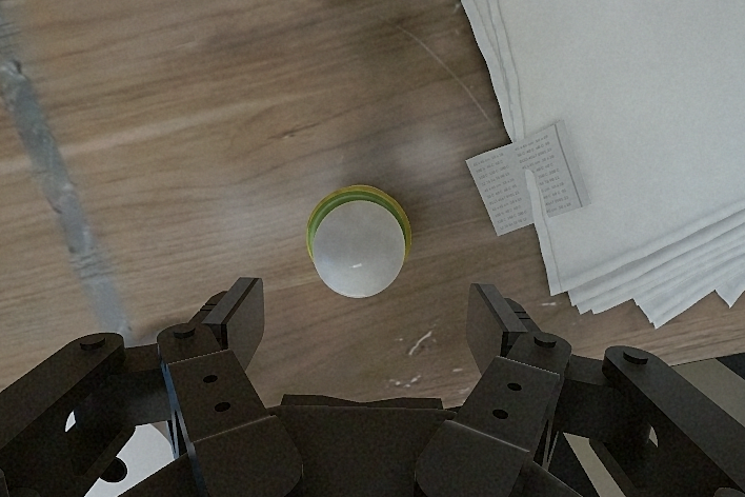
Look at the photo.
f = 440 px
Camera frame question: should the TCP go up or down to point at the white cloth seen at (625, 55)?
Up
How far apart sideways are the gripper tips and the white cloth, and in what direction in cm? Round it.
13 centimeters right
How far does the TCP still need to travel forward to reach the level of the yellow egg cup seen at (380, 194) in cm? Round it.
About 8 centimeters
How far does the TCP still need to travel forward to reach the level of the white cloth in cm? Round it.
About 11 centimeters
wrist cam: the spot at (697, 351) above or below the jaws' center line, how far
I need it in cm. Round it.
8 centimeters down
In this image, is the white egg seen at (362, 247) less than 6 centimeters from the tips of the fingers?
Yes
